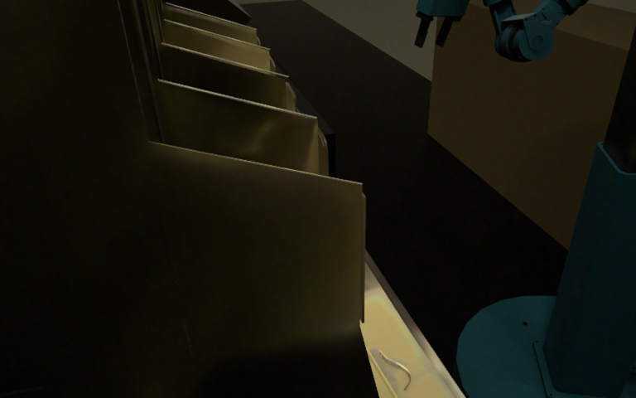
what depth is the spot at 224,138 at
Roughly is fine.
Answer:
roughly 33 centimetres
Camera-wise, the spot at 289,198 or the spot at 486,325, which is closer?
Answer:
the spot at 289,198
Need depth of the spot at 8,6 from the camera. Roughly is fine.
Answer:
roughly 19 centimetres
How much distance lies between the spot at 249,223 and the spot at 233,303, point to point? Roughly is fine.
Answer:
roughly 5 centimetres
